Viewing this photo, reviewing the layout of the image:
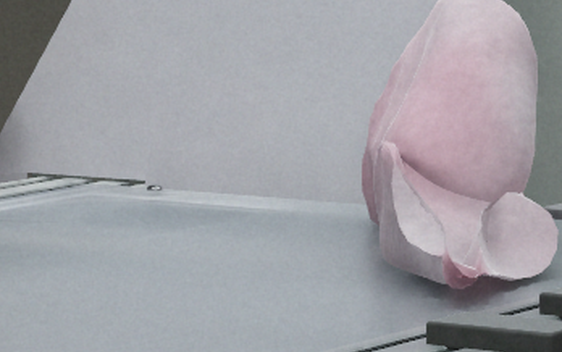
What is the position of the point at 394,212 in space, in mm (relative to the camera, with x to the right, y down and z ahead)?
(56, 18, 1725)

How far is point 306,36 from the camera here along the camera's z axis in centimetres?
200.3

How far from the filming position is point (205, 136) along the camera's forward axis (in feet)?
6.74

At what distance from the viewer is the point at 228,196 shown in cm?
202.0

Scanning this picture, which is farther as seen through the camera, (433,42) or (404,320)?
(433,42)

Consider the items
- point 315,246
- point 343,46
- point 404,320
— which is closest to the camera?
point 404,320

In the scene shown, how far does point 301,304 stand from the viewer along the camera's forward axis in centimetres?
162.9

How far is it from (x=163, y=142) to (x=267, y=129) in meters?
0.08

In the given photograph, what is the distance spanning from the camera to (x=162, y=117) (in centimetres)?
207.4

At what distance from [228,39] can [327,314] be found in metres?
0.46

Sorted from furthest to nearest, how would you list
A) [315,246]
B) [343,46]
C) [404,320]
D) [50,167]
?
[50,167] > [343,46] > [315,246] > [404,320]

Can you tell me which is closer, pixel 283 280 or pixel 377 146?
pixel 283 280

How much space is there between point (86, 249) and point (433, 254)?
25.2 cm

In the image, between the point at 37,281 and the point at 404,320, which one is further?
the point at 37,281

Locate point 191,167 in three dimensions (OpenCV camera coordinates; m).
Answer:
(-0.053, -0.005, 2.065)

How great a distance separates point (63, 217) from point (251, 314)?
359mm

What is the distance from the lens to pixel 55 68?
6.953 feet

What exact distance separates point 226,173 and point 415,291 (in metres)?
0.41

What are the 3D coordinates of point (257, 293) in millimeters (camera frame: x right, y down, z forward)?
(-11, 56, 1665)

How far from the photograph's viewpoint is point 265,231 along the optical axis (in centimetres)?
187.1

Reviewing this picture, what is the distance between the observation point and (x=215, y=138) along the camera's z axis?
2051mm

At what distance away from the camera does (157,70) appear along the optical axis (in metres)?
2.07

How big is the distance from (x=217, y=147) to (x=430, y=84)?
0.31m
